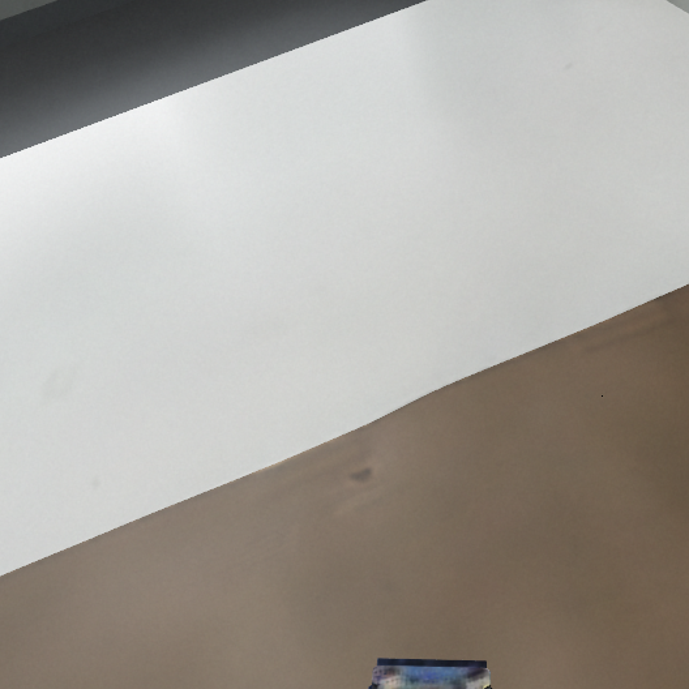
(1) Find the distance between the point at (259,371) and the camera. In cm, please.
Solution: 46.4 centimeters
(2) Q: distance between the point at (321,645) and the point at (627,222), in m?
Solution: 0.329 meters
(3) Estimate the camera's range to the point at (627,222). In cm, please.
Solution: 47.1 centimeters
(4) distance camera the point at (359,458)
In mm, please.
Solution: 386 millimeters
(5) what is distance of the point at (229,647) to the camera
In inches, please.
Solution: 13.1 inches
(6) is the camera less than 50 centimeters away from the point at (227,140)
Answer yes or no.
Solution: No
